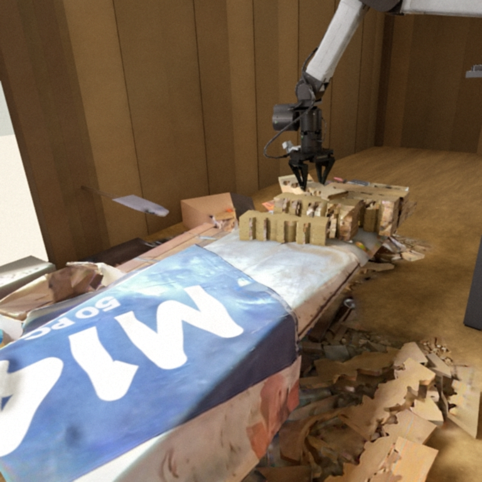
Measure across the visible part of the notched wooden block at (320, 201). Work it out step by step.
Actual size: about 23.4 cm
Edges: (274, 197), (359, 205)
Size in the image = sqrt((359 - 274)^2 + (205 - 197)^2) = 85 px
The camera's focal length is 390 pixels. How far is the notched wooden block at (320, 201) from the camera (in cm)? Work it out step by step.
Depth = focal length * actual size / size in the image = 390 * 23.4 / 85 = 107.4 cm
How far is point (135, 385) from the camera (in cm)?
57.5
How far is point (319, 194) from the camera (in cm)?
102.6
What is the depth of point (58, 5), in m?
1.289
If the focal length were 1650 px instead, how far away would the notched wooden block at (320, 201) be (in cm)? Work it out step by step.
Depth = focal length * actual size / size in the image = 1650 * 23.4 / 85 = 454.2 cm
